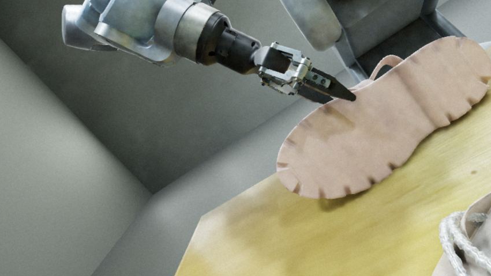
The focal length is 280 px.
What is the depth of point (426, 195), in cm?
28.1
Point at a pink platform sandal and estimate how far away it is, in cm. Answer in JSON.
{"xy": [411, 110], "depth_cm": 34.8}
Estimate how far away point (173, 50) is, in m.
0.349
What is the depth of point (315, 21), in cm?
42.6
